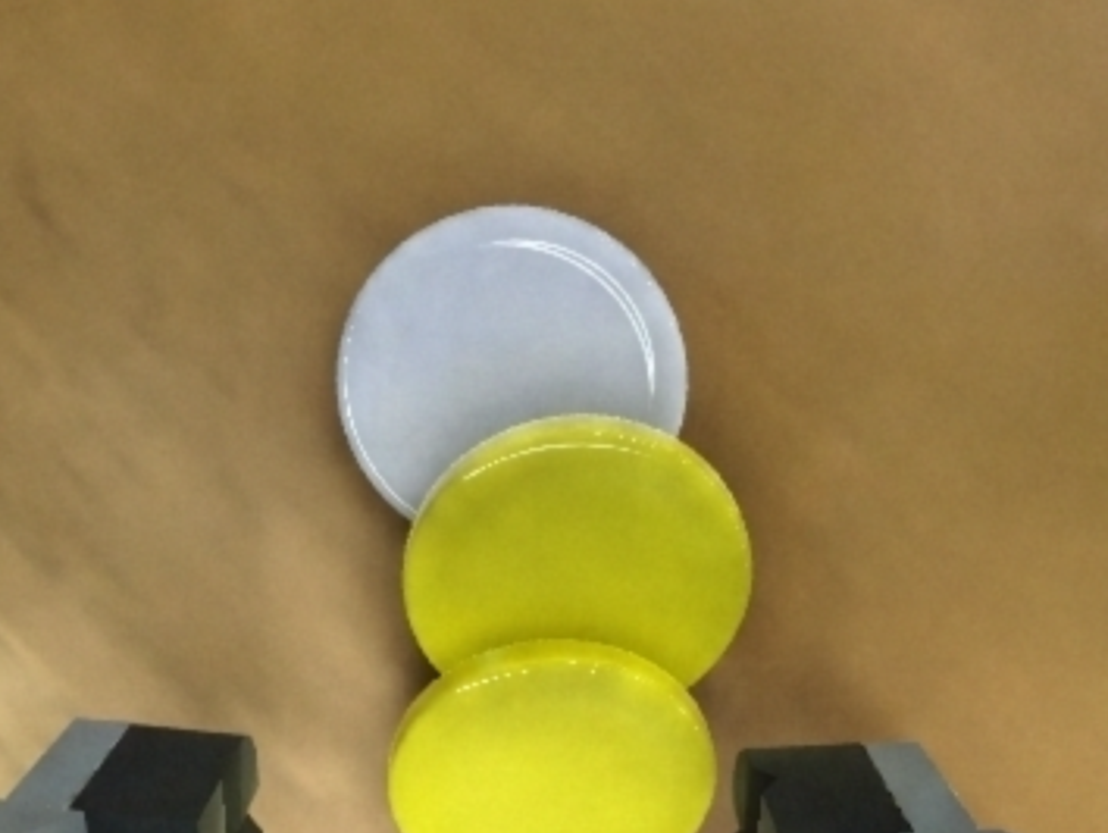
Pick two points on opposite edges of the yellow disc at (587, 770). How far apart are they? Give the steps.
Actual span ≈ 2.9 cm
Endpoints: (388, 770), (716, 770)
Span in pixels = 716 - 388 = 328 px
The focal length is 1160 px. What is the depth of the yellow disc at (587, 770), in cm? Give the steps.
Distance from the camera = focal length · actual span / span in pixels = 1160 · 2.9 / 328 = 10.3 cm
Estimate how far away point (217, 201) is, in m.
0.099
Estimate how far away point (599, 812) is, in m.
0.100
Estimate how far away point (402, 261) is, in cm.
9.5
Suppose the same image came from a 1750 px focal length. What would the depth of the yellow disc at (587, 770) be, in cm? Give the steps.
Distance from the camera = focal length · actual span / span in pixels = 1750 · 2.9 / 328 = 15.5 cm
